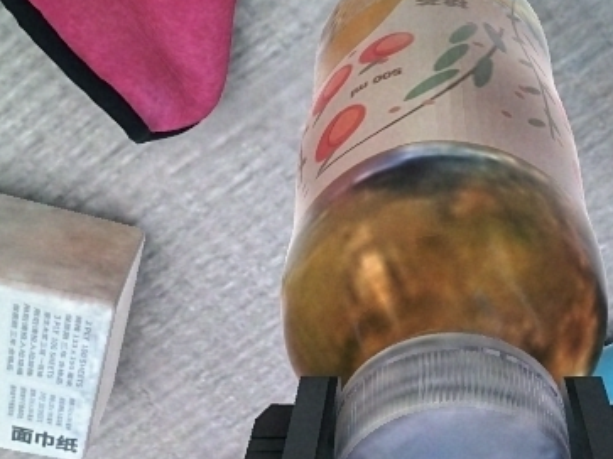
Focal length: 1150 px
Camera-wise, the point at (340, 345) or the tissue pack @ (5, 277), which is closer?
the point at (340, 345)
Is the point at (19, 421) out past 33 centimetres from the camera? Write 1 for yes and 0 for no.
1
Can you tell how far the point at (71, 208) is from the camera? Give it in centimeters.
47.9 centimetres
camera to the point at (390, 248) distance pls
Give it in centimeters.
20.0 centimetres
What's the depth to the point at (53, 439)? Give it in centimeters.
47.0 centimetres
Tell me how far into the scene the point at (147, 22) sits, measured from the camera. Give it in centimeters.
40.3 centimetres
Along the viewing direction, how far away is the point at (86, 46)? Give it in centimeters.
40.6 centimetres
